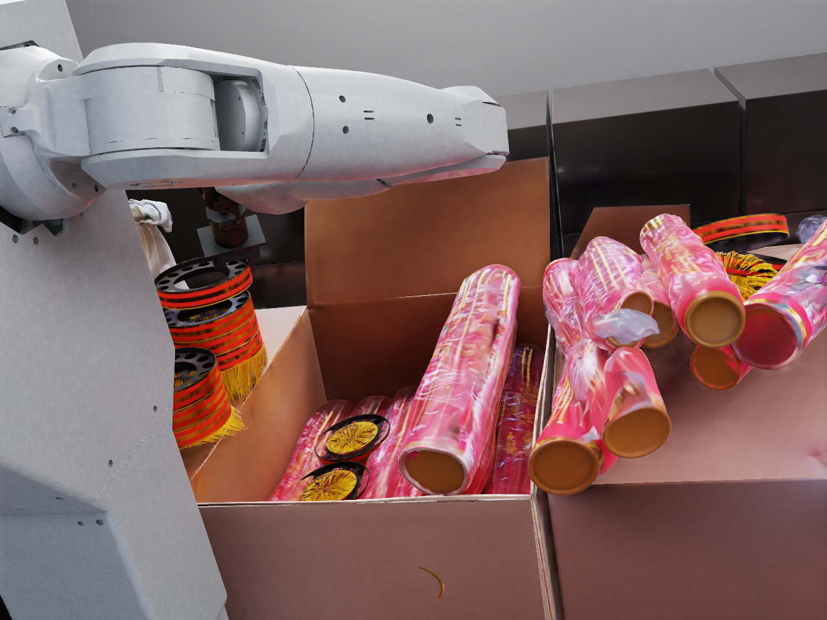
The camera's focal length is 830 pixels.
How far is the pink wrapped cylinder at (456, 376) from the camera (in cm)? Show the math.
Real span ≈ 12.4 cm
Edge pixels: (427, 368), (500, 390)
Apparent span = √((500 − 427)² + (390 − 368)²) = 76 px
Distance = focal length × real span ÷ apparent span = 830 × 12.4 ÷ 76 = 135.4 cm
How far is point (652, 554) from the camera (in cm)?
112.5
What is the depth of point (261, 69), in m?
0.759
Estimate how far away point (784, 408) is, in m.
1.177
